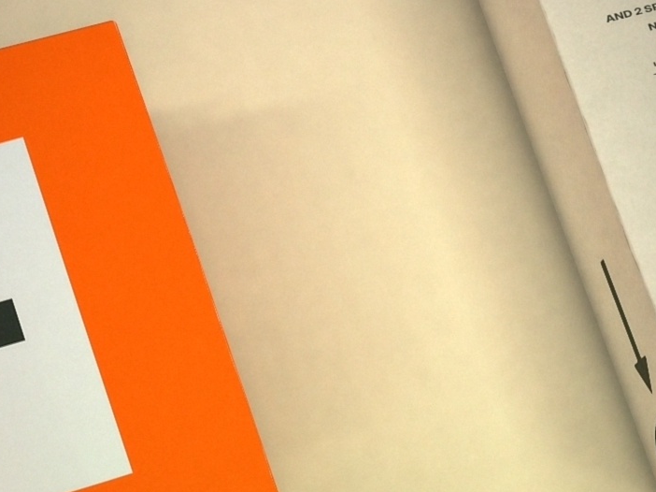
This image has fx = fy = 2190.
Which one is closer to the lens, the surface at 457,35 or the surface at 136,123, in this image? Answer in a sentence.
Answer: The surface at 136,123 is nearer the lens.
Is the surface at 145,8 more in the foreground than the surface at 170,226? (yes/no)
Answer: No.
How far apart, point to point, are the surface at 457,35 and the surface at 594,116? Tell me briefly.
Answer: Close to 2.0 inches.
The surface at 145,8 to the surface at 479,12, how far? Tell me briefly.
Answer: About 3.0 inches, straight-line.
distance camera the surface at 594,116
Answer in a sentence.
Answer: The camera is 18.1 inches from the surface at 594,116.
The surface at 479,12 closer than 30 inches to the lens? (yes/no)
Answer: Yes.
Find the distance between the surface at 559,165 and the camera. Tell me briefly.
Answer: Depth: 18.8 inches.
